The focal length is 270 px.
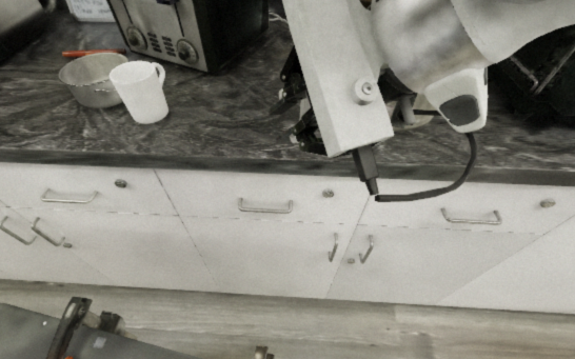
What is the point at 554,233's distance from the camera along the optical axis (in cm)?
59.4

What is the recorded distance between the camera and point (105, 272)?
92.0cm

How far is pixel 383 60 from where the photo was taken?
18.7 centimetres

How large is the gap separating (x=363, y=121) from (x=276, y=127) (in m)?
0.335

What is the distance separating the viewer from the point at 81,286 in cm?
112.9

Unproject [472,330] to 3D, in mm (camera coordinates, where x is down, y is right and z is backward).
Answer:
(580, 709, -1072)

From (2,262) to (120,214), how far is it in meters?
0.684

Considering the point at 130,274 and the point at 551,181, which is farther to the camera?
the point at 130,274

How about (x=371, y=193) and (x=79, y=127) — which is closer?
(x=371, y=193)

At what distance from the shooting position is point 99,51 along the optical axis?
62.9cm

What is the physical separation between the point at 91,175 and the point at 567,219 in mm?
927

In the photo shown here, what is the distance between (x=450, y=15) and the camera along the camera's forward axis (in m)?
0.155

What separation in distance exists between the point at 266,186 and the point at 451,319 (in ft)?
3.434

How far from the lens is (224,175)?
1.600 ft

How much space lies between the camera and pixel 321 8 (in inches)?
6.40

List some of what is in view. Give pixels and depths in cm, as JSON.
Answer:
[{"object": "cupboard door", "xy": [402, 279], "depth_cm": 84.1}, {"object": "cabinet door", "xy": [158, 237], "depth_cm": 69.5}]

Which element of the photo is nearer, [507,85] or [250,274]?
[507,85]

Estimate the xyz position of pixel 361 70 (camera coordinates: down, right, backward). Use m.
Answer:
(-0.065, 0.044, -0.162)
